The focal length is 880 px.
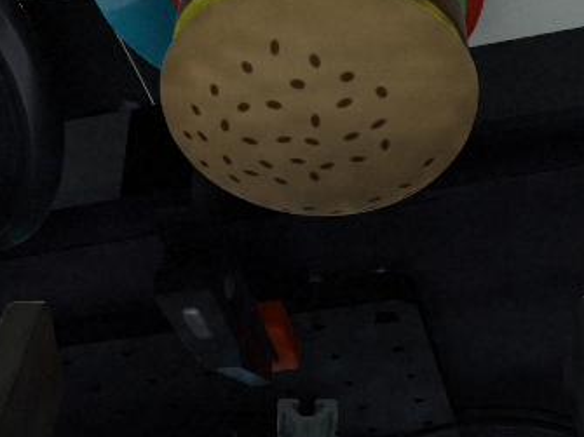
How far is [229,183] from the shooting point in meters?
0.19

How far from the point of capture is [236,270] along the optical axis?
27.0 centimetres

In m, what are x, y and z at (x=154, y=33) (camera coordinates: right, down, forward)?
(-0.037, -0.050, 0.236)

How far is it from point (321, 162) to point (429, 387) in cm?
21.4

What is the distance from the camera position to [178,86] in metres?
0.18

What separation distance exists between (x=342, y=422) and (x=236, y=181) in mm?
235

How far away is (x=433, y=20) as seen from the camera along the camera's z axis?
0.17 meters

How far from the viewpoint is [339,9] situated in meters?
0.16

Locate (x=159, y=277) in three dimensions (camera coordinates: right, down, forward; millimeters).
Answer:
(-36, 16, 242)

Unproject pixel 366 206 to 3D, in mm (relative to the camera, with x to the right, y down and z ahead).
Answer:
(17, -3, 196)

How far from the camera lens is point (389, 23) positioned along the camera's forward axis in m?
0.17

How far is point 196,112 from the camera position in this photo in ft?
0.58

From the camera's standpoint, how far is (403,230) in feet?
0.97

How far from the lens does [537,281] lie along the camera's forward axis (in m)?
0.33
